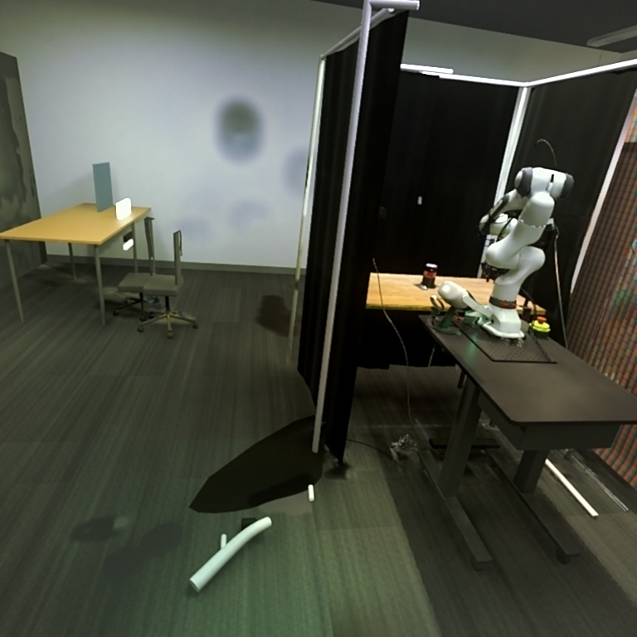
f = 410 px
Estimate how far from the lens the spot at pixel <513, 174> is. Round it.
Approximately 2.8 m.

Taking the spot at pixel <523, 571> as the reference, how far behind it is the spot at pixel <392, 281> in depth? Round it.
Approximately 0.9 m.

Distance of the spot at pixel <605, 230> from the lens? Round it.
Approximately 2.4 m.

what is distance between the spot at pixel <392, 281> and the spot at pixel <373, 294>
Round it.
Approximately 0.3 m.

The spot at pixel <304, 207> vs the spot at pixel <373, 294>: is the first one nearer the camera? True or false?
False.

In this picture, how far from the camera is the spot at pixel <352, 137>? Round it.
Approximately 1.7 m.

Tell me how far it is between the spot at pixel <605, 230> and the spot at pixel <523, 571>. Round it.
Approximately 1.9 m.

